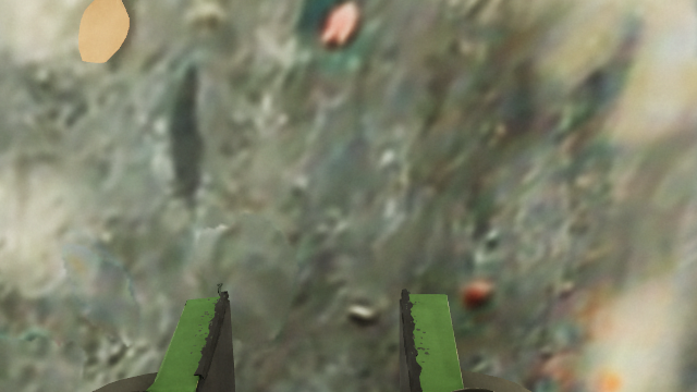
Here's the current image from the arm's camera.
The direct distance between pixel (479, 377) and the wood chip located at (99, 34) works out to 12.6cm.
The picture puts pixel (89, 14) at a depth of 18.9cm.
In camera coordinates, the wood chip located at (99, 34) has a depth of 19.2cm.
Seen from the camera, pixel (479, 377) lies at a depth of 12.4cm.
